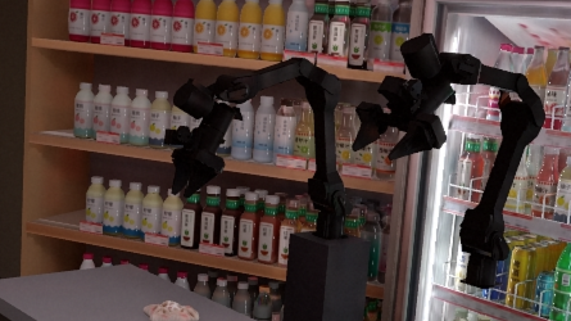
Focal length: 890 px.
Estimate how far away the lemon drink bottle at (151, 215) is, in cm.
284.4
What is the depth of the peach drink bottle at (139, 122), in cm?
280.8
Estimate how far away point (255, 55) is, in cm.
268.7
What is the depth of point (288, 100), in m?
2.646
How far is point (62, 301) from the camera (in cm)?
195.9
